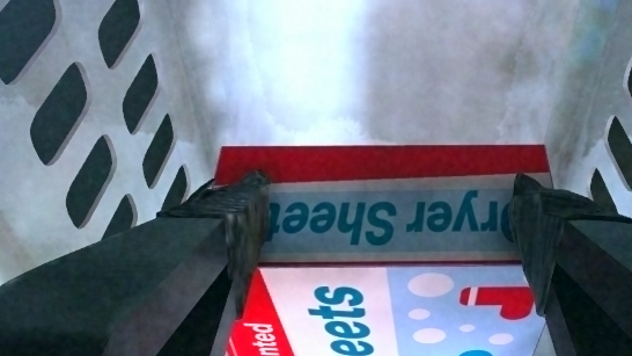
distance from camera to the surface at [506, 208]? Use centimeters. 14.8 cm
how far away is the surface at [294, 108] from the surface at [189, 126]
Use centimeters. 3.9 cm
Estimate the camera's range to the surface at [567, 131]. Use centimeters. 25.0 cm
